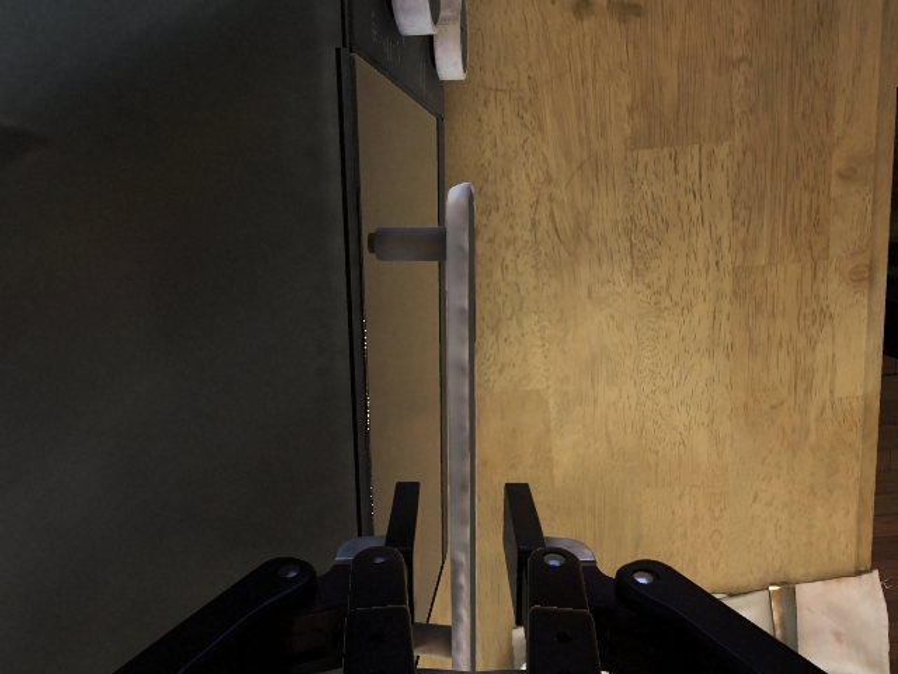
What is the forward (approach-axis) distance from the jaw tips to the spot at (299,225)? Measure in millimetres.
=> 35 mm
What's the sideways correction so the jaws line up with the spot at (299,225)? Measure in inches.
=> left: 2.1 in
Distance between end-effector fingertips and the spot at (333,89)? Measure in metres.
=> 0.137 m
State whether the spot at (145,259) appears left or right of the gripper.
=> left
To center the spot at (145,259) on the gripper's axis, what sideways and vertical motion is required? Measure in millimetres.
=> left: 105 mm, up: 73 mm
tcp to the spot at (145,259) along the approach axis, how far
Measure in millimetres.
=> 36 mm
